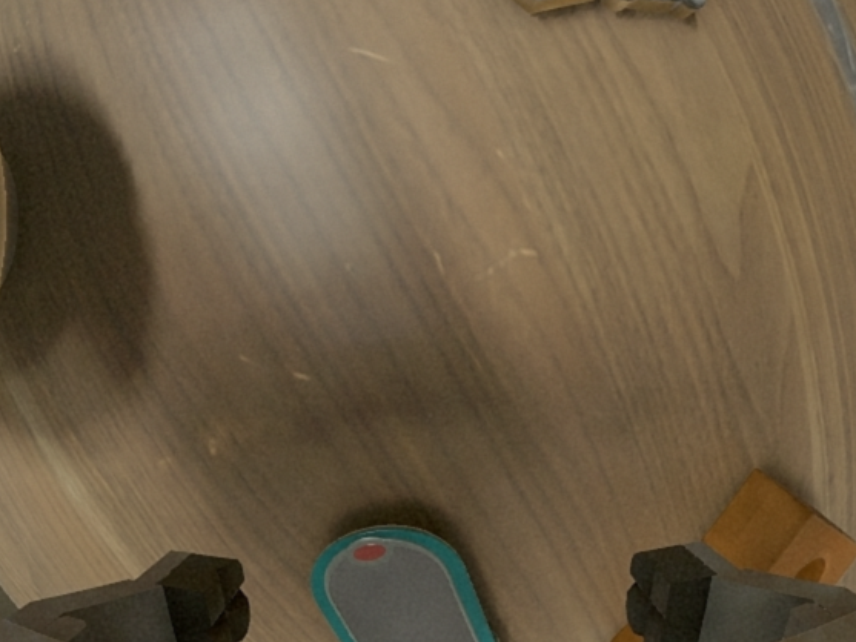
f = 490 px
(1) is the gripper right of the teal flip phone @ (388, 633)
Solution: yes
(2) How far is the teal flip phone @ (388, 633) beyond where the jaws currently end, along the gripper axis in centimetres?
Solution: About 6.1 centimetres along the axis.
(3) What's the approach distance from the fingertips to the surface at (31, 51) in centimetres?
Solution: Approximately 2.8 centimetres.
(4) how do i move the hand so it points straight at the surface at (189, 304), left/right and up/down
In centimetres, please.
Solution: Slide 7.5 centimetres left and 6.0 centimetres up.
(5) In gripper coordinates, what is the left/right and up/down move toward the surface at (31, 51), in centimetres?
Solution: Shift 14.6 centimetres left and 15.3 centimetres up.
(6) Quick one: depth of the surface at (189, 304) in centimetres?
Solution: 13.6 centimetres, roughly.
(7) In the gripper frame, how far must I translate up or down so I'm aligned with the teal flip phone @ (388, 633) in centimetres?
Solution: Move 5.3 centimetres down.
